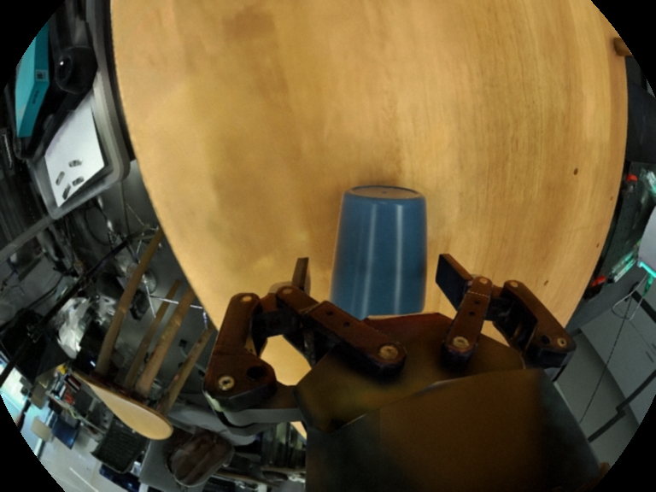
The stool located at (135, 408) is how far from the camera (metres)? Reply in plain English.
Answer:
In this image, the depth of the stool located at (135, 408) is roughly 0.44 metres.
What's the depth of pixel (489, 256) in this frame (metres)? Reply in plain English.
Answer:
The camera is separated from pixel (489, 256) by 0.22 metres.
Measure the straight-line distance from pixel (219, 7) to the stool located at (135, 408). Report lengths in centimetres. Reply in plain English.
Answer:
Measured point to point, pixel (219, 7) and the stool located at (135, 408) are 85 centimetres apart.
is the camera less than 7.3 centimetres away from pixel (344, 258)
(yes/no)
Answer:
no
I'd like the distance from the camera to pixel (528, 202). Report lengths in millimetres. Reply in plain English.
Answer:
Pixel (528, 202) sits 192 millimetres from the camera.
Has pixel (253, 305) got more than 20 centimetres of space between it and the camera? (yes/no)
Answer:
no
